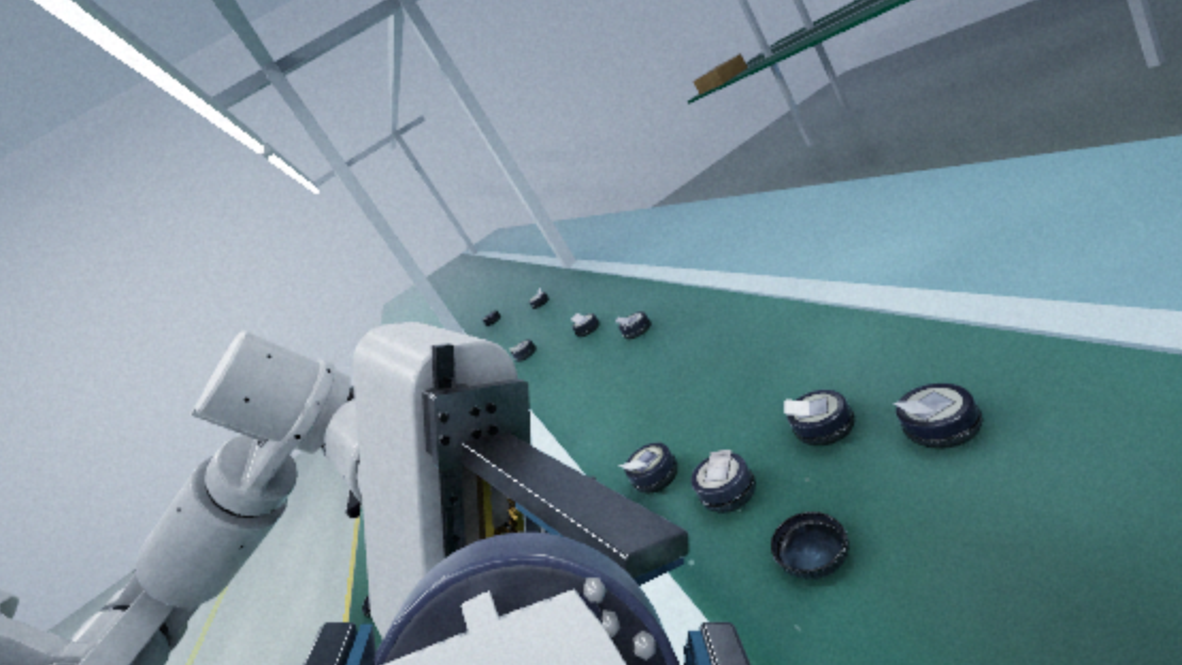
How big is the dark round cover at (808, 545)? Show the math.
Real span ≈ 5.8 cm
Opposite edges: (770, 545), (849, 545)
Apparent span = 849 − 770 = 79 px
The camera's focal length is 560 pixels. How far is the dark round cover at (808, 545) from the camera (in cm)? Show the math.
Distance from the camera = focal length × real span / apparent span = 560 × 5.8 / 79 = 41.1 cm
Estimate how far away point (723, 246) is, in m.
1.101
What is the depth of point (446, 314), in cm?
162.4
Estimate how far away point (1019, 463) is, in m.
0.388
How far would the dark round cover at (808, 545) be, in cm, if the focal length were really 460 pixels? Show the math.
Distance from the camera = focal length × real span / apparent span = 460 × 5.8 / 79 = 33.8 cm
